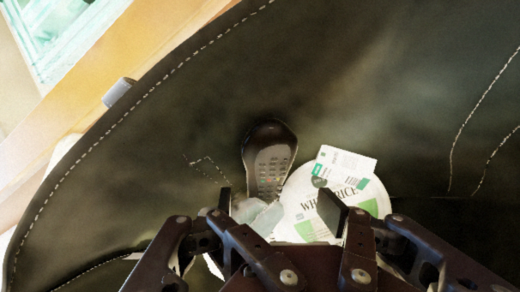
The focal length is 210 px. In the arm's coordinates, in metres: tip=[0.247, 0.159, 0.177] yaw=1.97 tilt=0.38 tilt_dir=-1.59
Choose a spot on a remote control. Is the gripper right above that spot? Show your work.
Remote control: pixel (260, 155)
Spot straight below the gripper: (284, 175)
Gap right in the image ≈ -0.025 m
Gap up in the image ≈ 0.027 m
Image right, in the arm's axes = (cos(yaw), sin(yaw)) = (cos(1.97), sin(1.97)) = (-0.389, 0.921)
Image up, in the arm's axes = (-sin(yaw), cos(yaw)) = (-0.921, -0.389)
Move = gap right × image right + gap up × image up = -0.025 × (-0.389, 0.921) + 0.027 × (-0.921, -0.389) = (-0.015, -0.034) m
Goal = tip + move = (0.247, 0.159) + (-0.015, -0.034) = (0.232, 0.125) m
Distance to move = √((-0.015)² + (-0.034)²) = 0.037 m
Lined up (within 0.02 m)? 0.037 ≥ 0.02, so no
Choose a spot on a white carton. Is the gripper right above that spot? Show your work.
White carton: pixel (330, 169)
Spot straight below the gripper: (284, 175)
Gap right in the image ≈ 0.053 m
Gap up in the image ≈ 0.007 m
Image right, in the arm's axes = (cos(yaw), sin(yaw)) = (cos(1.97), sin(1.97)) = (-0.389, 0.921)
Image up, in the arm's axes = (-sin(yaw), cos(yaw)) = (-0.921, -0.389)
Move = gap right × image right + gap up × image up = 0.053 × (-0.389, 0.921) + 0.007 × (-0.921, -0.389) = (-0.027, 0.046) m
Goal = tip + move = (0.247, 0.159) + (-0.027, 0.046) = (0.220, 0.205) m
Distance to move = √((-0.027)² + 0.046²) = 0.053 m
Lined up (within 0.02 m)? 0.053 ≥ 0.02, so no
